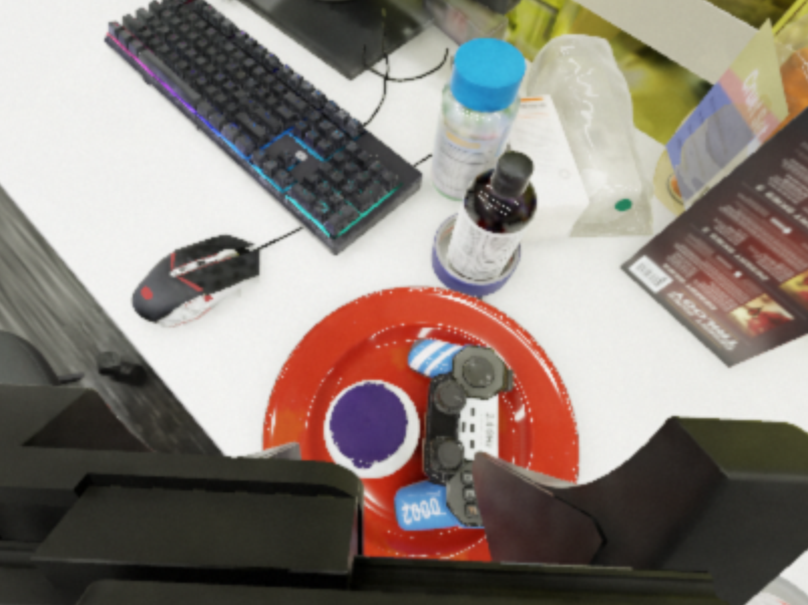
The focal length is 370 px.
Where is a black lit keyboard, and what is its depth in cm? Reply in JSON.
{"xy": [250, 85], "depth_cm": 42.8}
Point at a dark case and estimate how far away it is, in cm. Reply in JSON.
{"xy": [786, 234], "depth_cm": 28.8}
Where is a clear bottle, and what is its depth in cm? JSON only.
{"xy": [461, 145], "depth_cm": 34.3}
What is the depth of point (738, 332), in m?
0.339
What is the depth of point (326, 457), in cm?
31.4
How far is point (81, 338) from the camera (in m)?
1.101
